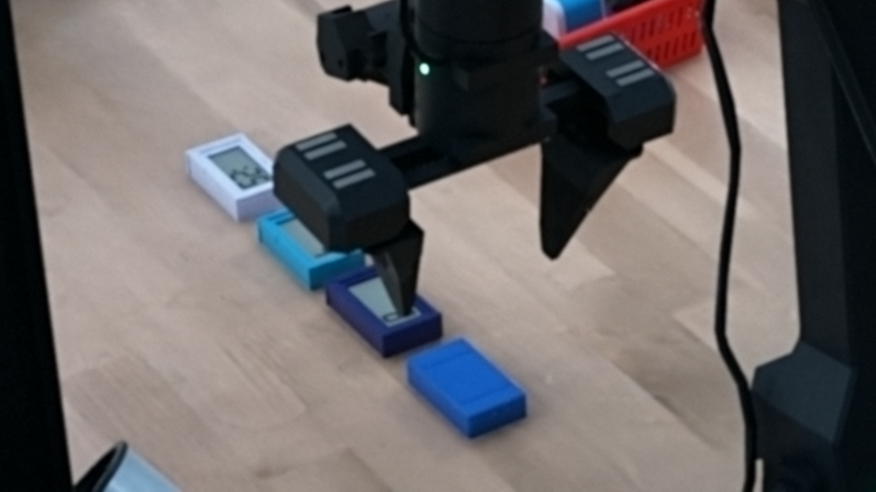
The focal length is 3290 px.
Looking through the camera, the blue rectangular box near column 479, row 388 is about 5.2 ft away.
